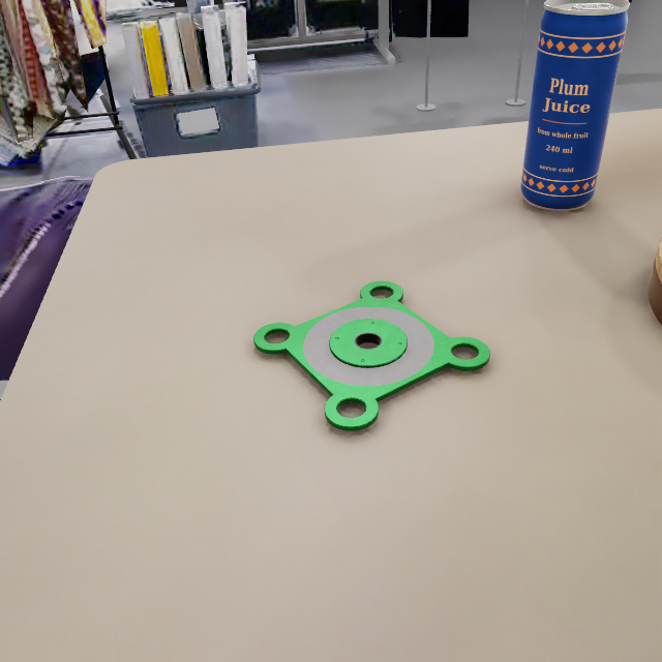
- Going by depth from the camera, is the surface at (581,124) the nearer one relative to the green plate at (407,343)?
- No.
- Would the surface at (260,571) be farther from the viewpoint than the surface at (660,249)?
- No.
- What is the distance between the camera and the surface at (187,547)?
- About 10.3 inches from the camera.
- I'm wondering how far the green plate at (407,343) is from the surface at (187,547).
- It's about 6.0 inches.
- Depth to the surface at (505,375), please.
- About 13.2 inches.
- Of the surface at (187,298) and the surface at (159,534), which has the smaller depth?
- Pretty sure it's the surface at (159,534).
